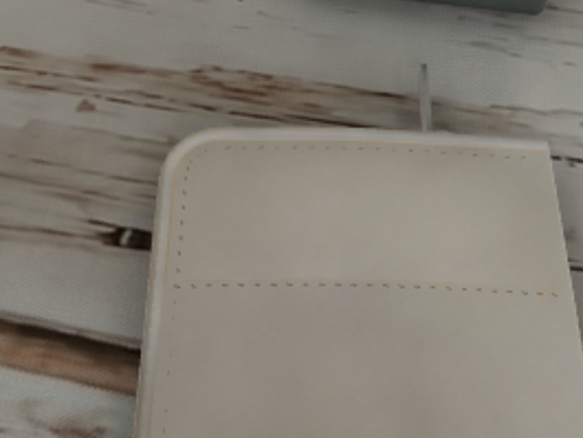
measured depth of the beige zip wallet near [388, 271] (inches): 6.0
nearest to cam (the point at [260, 155]|the point at [291, 353]): point at [291, 353]
the beige zip wallet near [388, 271] distance from the point at [353, 397] (inches): 1.1
